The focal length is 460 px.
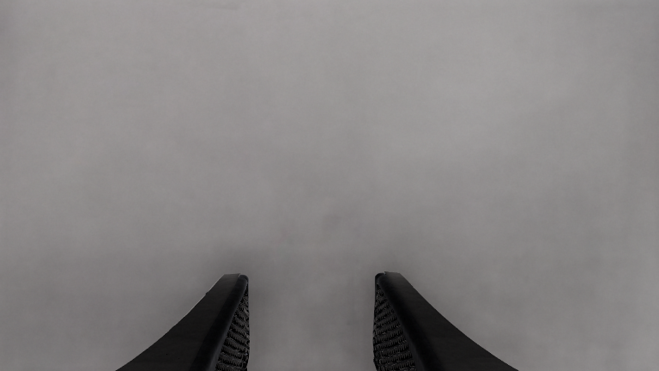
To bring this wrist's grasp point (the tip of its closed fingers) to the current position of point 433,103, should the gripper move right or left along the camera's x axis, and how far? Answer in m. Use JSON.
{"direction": "right", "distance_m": 0.040}

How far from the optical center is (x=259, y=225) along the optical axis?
154mm

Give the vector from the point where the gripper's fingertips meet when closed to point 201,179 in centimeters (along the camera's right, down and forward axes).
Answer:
(-3.9, -3.3, 3.3)

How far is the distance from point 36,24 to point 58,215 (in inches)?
2.58

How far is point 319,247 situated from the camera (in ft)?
0.507

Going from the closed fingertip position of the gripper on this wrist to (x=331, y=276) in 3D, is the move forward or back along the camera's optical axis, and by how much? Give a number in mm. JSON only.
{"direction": "forward", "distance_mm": 32}

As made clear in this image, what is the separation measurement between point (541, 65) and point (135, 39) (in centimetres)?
13.9

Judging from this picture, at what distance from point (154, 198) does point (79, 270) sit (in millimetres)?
34

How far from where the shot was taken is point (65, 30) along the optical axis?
0.157m

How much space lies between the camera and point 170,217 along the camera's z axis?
0.154 m

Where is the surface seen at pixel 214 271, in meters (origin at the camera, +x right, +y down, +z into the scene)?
(-0.038, 0.029, 0.153)

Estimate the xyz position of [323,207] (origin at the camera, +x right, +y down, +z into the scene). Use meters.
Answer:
(-0.002, 0.007, 0.155)

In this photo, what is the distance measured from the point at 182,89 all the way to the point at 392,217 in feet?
0.272

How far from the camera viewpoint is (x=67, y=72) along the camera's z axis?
0.156m

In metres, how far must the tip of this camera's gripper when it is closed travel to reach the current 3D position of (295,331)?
0.035

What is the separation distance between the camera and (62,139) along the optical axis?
6.10 inches

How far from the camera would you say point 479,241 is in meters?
0.155

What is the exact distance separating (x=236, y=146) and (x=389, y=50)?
0.203ft

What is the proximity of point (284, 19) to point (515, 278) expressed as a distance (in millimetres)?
117

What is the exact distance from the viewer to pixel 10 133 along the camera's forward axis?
0.508 ft

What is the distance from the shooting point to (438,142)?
157 mm

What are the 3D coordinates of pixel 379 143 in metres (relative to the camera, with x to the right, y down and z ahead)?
(0.017, -0.014, 0.157)
